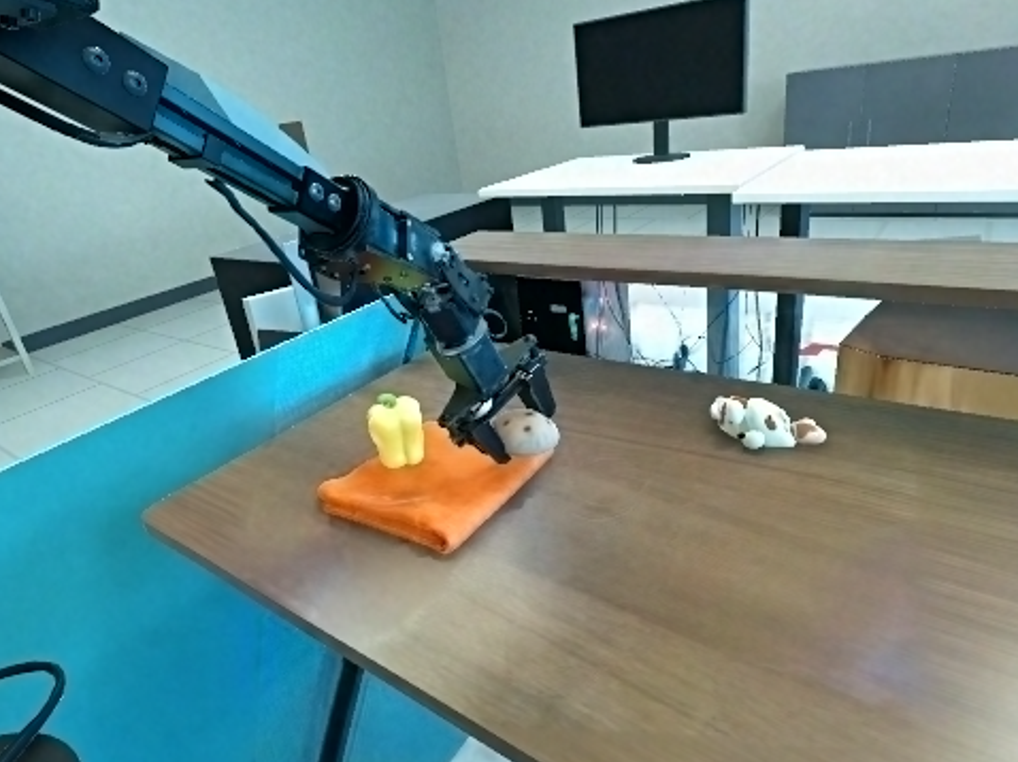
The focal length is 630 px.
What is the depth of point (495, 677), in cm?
35.8
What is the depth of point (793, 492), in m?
0.47
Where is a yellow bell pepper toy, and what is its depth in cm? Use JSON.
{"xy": [388, 424], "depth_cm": 52.2}
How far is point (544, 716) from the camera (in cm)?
33.3
